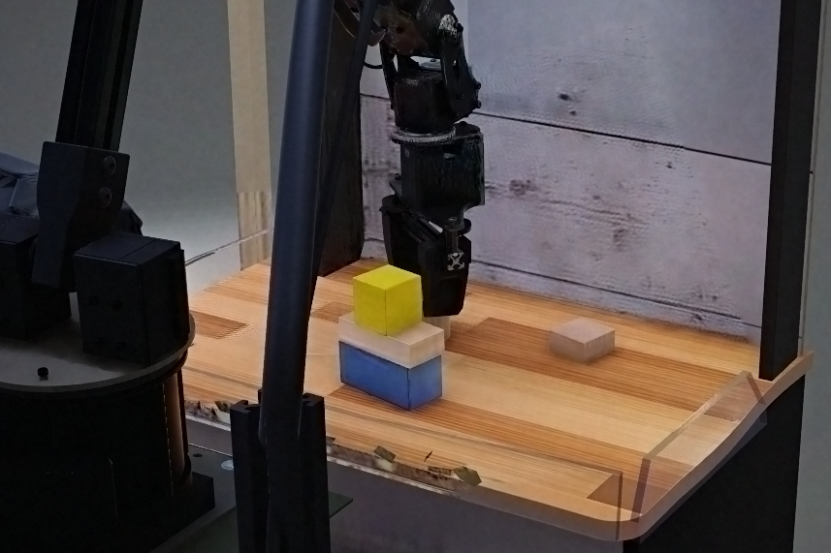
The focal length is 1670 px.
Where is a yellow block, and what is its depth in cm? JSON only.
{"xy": [388, 306], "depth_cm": 95.6}
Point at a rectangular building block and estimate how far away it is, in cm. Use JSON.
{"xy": [359, 368], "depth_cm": 99.1}
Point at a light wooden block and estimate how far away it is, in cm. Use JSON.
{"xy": [414, 343], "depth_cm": 95.6}
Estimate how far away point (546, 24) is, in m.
1.07
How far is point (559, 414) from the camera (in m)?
0.97
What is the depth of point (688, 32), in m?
1.02
